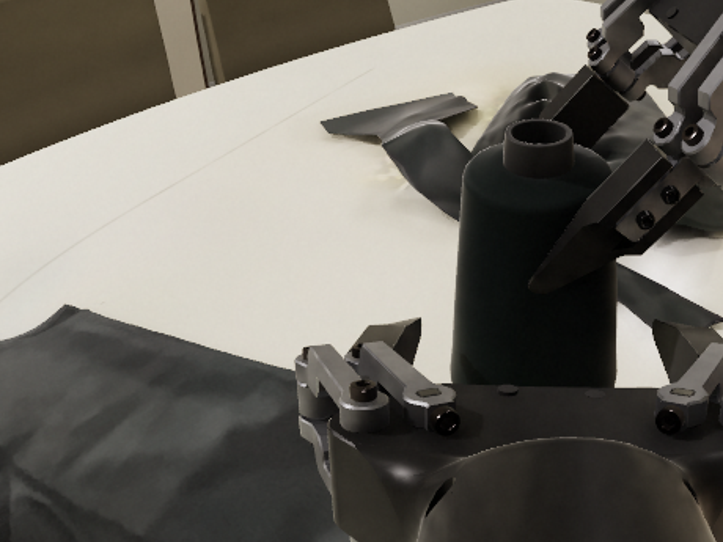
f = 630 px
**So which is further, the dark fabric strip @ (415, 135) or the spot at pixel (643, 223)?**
dark fabric strip @ (415, 135)

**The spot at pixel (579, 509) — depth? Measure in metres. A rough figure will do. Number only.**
0.07

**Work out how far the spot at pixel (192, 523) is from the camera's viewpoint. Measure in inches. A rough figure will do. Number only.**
14

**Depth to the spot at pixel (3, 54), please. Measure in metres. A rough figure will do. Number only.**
1.03

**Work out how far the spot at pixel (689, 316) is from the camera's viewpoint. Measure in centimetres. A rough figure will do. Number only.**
43

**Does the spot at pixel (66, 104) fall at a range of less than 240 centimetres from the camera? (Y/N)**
Y

